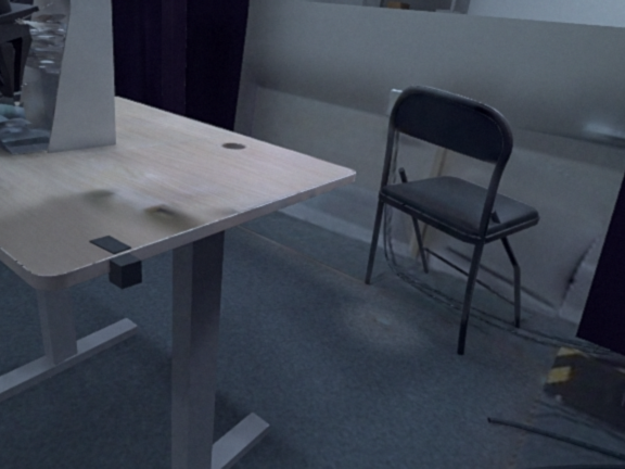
1. What's the camera's distance to the black folding chair at <444, 127> (cm)? Digits only.
140
2. Please determine how far apart the point at <596, 275> and the black folding chair at <444, 127> are. Measure in cm. Digits only.
64
3. Find the distance between the point at <2, 407> and the camera. Measure in cm. Digits only.
110
4. The point at <596, 275> vs the point at <32, 265>: how much deeper into the scene is the first (cm)? Digits only.
102
